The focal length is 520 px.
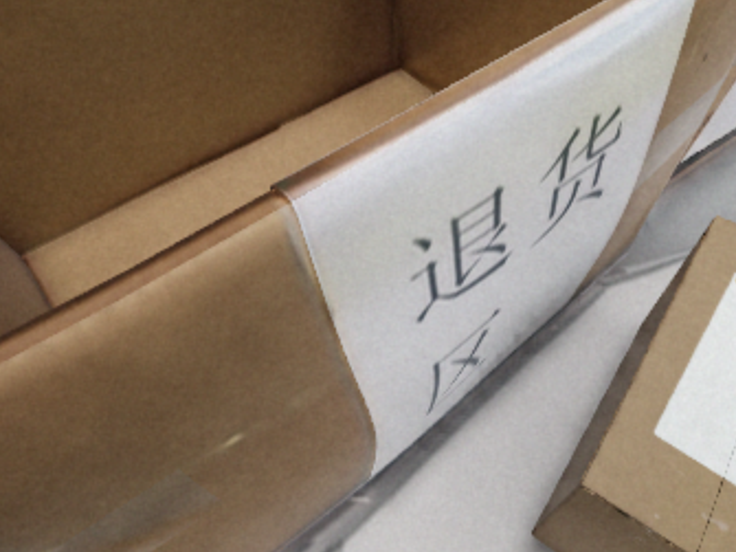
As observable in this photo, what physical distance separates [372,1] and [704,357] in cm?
49.4

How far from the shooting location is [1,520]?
16.5 centimetres

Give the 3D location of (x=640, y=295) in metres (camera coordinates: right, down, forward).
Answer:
(0.259, 0.020, 0.448)

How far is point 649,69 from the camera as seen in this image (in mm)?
224

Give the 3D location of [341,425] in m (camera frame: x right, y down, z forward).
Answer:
(-0.008, 0.070, 0.241)

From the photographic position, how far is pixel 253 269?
0.512 feet

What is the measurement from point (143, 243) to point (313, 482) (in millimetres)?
336

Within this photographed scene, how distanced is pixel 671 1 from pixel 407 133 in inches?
5.61

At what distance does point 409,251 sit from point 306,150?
0.409 m

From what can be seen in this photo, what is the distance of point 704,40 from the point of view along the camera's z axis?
0.252 metres

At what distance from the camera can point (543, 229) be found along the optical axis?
25.3 centimetres

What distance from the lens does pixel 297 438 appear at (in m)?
0.226

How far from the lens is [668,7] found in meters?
0.207

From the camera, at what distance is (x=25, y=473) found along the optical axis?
158mm

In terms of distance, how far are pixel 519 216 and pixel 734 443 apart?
158 millimetres

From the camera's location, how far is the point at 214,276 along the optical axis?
14.9 centimetres

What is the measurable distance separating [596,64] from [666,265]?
13.49 inches

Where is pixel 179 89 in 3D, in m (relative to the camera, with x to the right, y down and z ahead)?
(-0.164, -0.170, 0.506)
